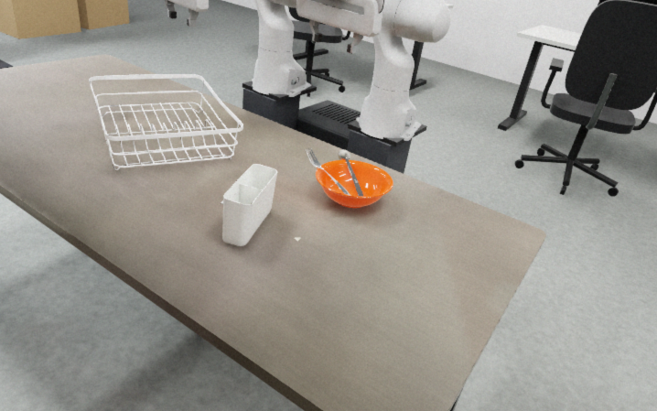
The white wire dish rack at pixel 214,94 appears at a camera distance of 1.28 m.
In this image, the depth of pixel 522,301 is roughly 2.02 m.
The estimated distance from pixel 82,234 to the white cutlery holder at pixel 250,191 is 0.30 m.
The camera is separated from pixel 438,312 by 0.80 m.
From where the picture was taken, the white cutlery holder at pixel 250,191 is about 0.91 m away.
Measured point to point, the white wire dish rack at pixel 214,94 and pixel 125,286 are 0.92 m apart.
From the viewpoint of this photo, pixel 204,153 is 1.19 m away.
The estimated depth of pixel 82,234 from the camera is 0.86 m.
